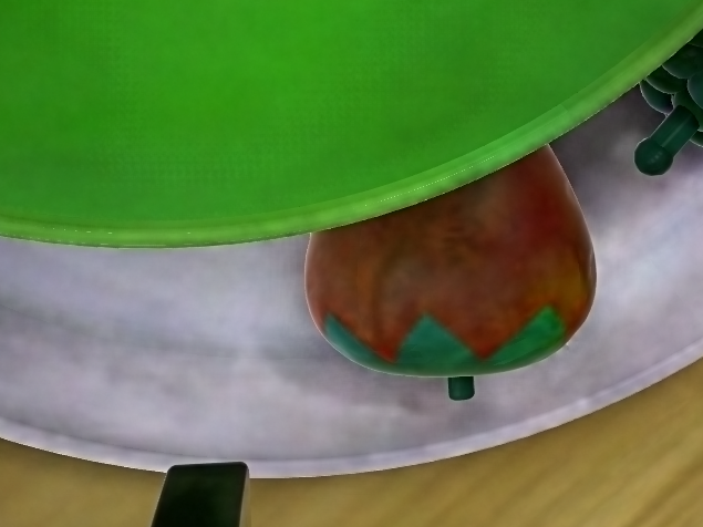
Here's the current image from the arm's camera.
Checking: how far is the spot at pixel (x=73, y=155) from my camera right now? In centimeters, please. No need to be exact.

13 centimeters

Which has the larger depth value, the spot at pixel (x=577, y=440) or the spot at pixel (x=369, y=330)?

the spot at pixel (x=577, y=440)

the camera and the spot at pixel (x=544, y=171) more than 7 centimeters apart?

yes

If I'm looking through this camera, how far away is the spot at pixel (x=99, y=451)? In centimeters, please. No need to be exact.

18 centimeters

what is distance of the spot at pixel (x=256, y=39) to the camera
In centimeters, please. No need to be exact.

15 centimeters

